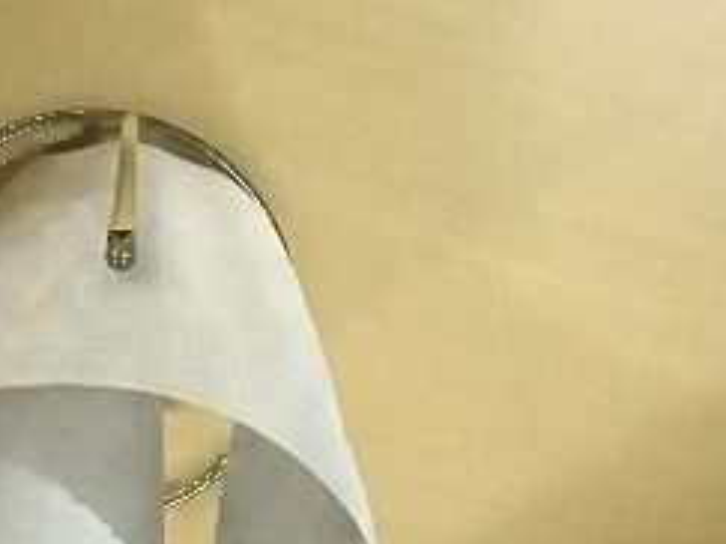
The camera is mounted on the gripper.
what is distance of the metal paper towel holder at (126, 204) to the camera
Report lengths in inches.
9.4 inches.

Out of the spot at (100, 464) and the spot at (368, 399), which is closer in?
The spot at (100, 464).

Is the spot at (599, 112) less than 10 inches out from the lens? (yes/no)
No.

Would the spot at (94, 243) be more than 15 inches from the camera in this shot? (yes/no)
No.

